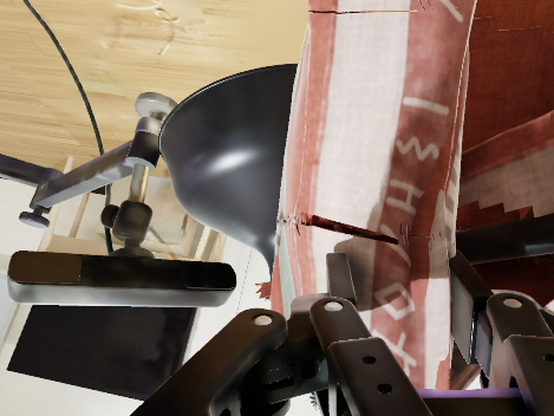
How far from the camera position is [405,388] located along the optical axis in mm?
85

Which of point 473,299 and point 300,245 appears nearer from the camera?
point 473,299

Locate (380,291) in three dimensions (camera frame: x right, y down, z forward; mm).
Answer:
(34, 28, 154)

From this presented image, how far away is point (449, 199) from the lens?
0.510ft

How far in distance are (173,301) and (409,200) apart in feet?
0.927

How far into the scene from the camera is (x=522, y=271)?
19.3 centimetres

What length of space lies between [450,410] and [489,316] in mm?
38

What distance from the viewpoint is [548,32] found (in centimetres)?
25.2

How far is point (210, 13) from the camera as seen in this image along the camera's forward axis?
177.7 cm

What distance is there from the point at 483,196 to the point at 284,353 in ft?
0.359

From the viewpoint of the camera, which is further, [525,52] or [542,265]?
[525,52]

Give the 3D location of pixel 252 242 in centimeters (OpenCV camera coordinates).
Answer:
(-1.9, 2.7, 36.4)

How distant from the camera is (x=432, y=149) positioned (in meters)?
0.149

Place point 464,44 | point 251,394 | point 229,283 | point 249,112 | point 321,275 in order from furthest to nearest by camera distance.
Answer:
1. point 229,283
2. point 249,112
3. point 321,275
4. point 464,44
5. point 251,394

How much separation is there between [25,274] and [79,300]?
0.045m

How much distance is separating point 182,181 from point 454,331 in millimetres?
243

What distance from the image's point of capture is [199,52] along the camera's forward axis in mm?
2003

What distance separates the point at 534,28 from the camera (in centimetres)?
25.7

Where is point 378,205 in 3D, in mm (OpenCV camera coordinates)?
(34, -1, 156)

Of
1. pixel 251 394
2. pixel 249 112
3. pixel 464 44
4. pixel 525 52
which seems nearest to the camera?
pixel 251 394

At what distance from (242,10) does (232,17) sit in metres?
0.063

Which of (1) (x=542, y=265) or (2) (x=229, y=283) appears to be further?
(2) (x=229, y=283)

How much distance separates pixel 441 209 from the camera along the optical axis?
146mm
